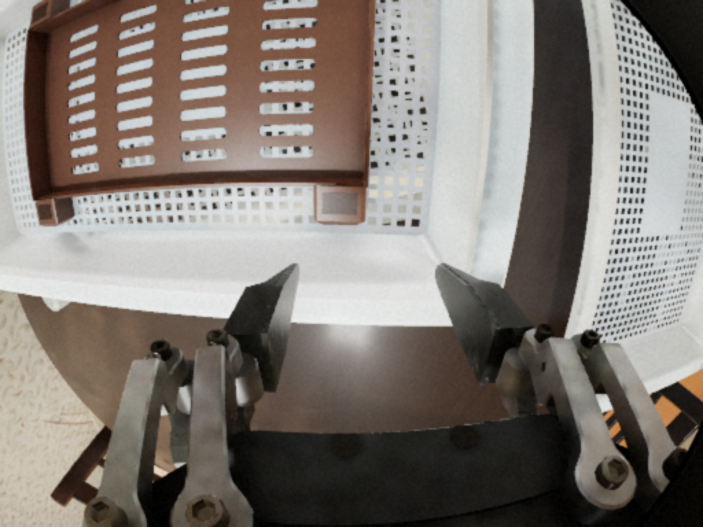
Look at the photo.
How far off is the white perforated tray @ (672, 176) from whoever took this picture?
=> About 0.226 m from the camera.
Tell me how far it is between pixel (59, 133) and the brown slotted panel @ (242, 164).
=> I get 0.193 m.
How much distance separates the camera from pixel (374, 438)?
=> Approximately 0.046 m.
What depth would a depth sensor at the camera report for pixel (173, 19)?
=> I'd say 0.170 m.
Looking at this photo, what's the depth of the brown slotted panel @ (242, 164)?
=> That's 0.217 m.
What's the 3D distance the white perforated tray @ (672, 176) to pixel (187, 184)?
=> I get 0.461 m.
